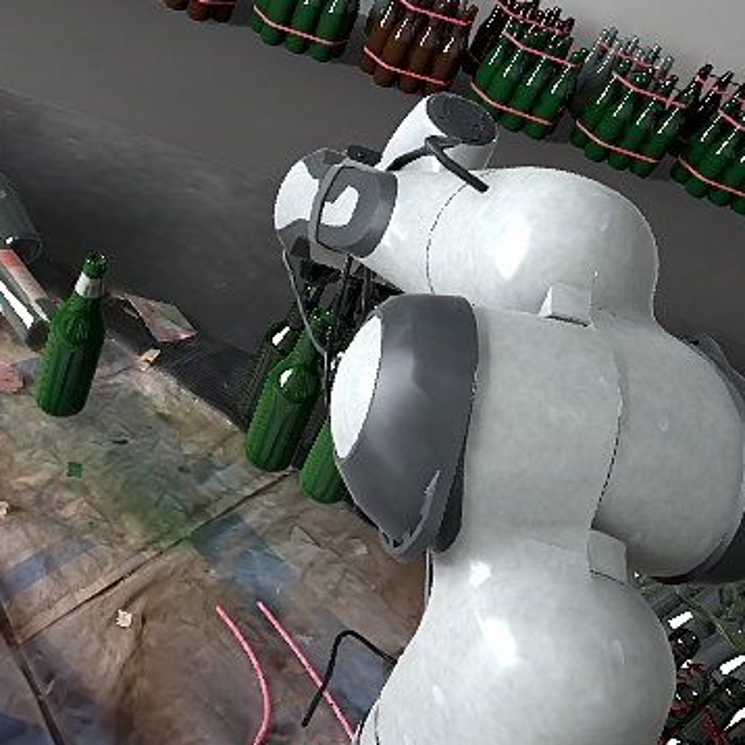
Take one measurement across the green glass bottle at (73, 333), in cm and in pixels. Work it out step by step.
Actual span ≈ 6.9 cm
Endpoints: (50, 327), (103, 342)
Apparent span = √((103 − 50)² + (342 − 327)²) = 55 px
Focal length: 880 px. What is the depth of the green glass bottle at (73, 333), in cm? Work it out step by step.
Depth = focal length × actual span ÷ apparent span = 880 × 6.9 ÷ 55 = 110.4 cm
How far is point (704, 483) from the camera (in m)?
0.376
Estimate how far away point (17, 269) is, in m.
1.292
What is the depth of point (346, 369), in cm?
40.0
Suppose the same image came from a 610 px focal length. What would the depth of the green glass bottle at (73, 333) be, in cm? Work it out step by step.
Depth = focal length × actual span ÷ apparent span = 610 × 6.9 ÷ 55 = 76.5 cm
